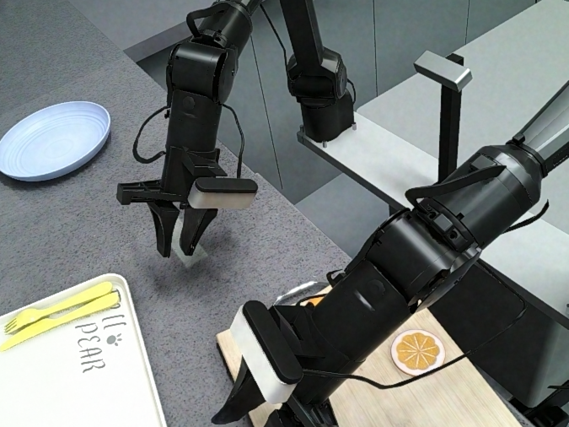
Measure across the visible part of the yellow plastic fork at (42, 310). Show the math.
Real span ≈ 15.3 cm
Opposite edges: (5, 326), (111, 284)
Span in pixels = √((111 - 5)² + (326 - 284)²) = 114 px
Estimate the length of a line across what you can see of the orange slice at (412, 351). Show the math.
Real span ≈ 5.7 cm
Opposite edges: (392, 360), (441, 340)
Span in pixels = √((441 - 392)² + (360 - 340)²) = 53 px
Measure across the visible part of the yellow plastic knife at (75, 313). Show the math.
Real span ≈ 16.5 cm
Opposite edges: (2, 343), (118, 296)
Span in pixels = √((118 - 2)² + (343 - 296)²) = 125 px
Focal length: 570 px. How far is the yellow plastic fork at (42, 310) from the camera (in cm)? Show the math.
Distance = focal length × real span / span in pixels = 570 × 15.3 / 114 = 76.5 cm
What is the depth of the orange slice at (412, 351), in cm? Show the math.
Distance = focal length × real span / span in pixels = 570 × 5.7 / 53 = 61.3 cm
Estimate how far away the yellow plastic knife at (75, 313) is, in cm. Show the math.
Distance = focal length × real span / span in pixels = 570 × 16.5 / 125 = 75.2 cm
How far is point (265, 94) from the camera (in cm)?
165.1
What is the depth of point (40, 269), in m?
0.846
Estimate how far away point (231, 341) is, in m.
0.671
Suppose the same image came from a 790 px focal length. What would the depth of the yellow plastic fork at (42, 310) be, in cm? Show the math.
Distance = focal length × real span / span in pixels = 790 × 15.3 / 114 = 106.0 cm
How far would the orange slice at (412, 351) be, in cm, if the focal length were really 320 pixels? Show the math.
Distance = focal length × real span / span in pixels = 320 × 5.7 / 53 = 34.4 cm
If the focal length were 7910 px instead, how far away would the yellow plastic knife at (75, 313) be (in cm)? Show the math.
Distance = focal length × real span / span in pixels = 7910 × 16.5 / 125 = 1044.1 cm
